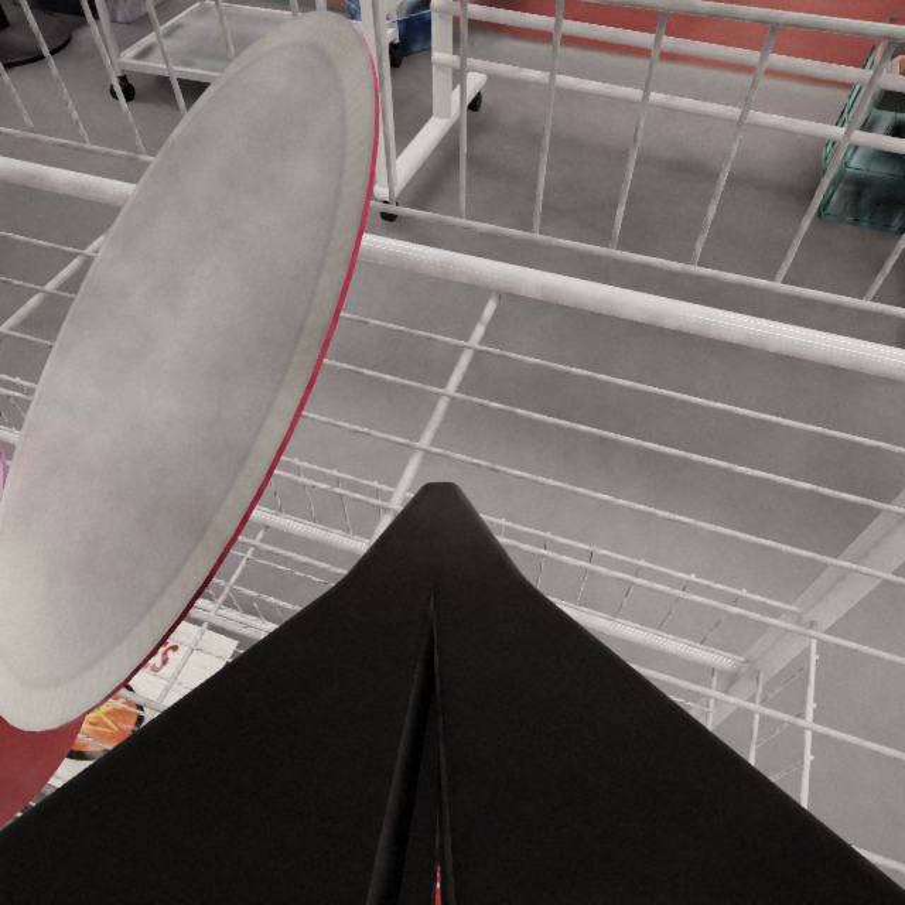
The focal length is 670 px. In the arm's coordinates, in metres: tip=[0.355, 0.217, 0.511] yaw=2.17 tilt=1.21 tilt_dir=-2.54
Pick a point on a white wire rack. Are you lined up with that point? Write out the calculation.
White wire rack: pixel (867, 555)
Spot straight below the gripper: (448, 884)
Offset right in the image ≈ 0.183 m
Offset up in the image ≈ 0.093 m
Image right, in the arm's axes = (cos(yaw), sin(yaw)) = (cos(2.17), sin(2.17)) = (-0.564, 0.826)
Image up, in the arm's axes = (-sin(yaw), cos(yaw)) = (-0.826, -0.564)
Move = offset right · image right + offset up · image up = 0.183 · (-0.564, 0.826) + 0.093 · (-0.826, -0.564) = (-0.180, 0.099) m
Target = tip + move = (0.355, 0.217) + (-0.180, 0.099) = (0.175, 0.316) m
Distance to move = √((-0.180)² + 0.099²) = 0.205 m
Lined up (within 0.02 m)? 0.205 ≥ 0.02, so no
